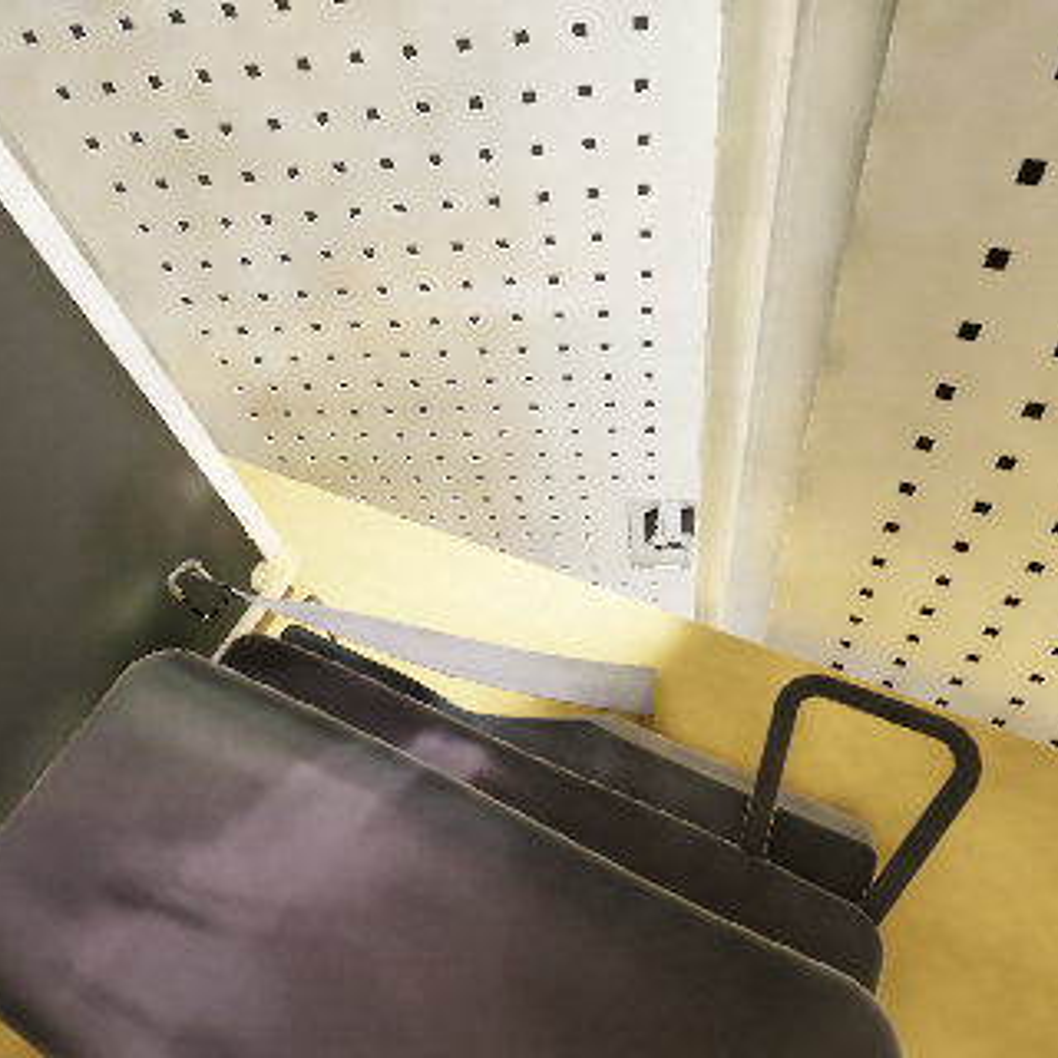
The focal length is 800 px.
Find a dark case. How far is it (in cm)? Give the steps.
Pixel: (355, 881)
Edge pixels: (29, 792), (885, 948)
Apparent size = √((885 - 29)² + (948 - 792)²) = 870 px
Real size ≈ 45.4 cm
Distance from the camera = focal length · real size / apparent size = 800 · 45.4 / 870 = 41.7 cm
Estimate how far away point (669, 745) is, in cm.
55.7
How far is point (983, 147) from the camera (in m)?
0.296
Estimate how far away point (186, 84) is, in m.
0.571
